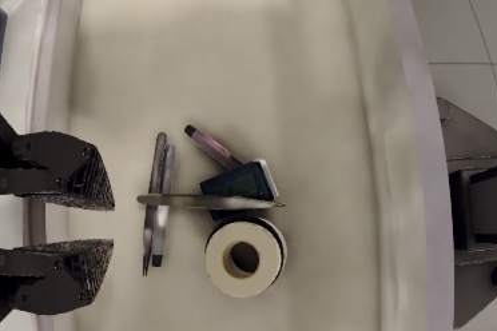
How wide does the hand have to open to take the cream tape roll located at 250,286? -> about 47 millimetres
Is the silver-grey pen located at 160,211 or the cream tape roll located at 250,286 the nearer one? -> the cream tape roll
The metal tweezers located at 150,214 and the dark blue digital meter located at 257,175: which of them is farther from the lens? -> the metal tweezers
